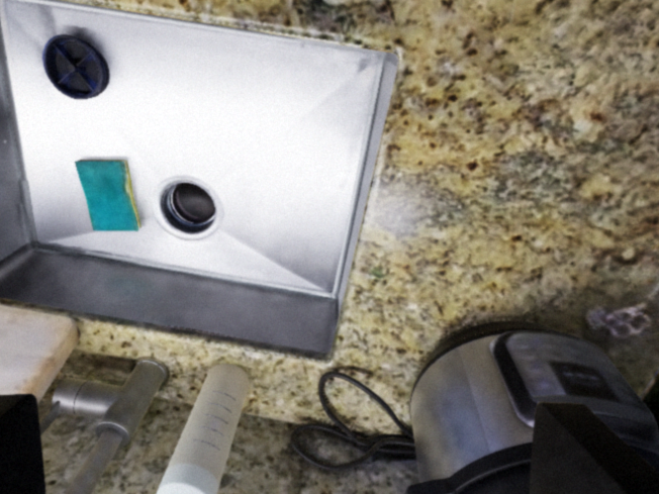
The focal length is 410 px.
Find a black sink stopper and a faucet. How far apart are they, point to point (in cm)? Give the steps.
Black sink stopper: at (69, 71), depth ≈ 56.0 cm
Faucet: at (142, 387), depth ≈ 54.8 cm
Offset across the image ≈ 43.7 cm
Depth offset = 56.0 - 54.8 = 1.2 cm
Total distance = √(offset across the image² + depth offset²) = √(43.7² + 1.2²) = 43.7 cm
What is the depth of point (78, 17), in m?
0.551
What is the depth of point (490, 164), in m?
0.426
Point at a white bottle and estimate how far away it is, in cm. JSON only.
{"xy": [187, 469], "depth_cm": 43.3}
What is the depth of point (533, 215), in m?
0.445
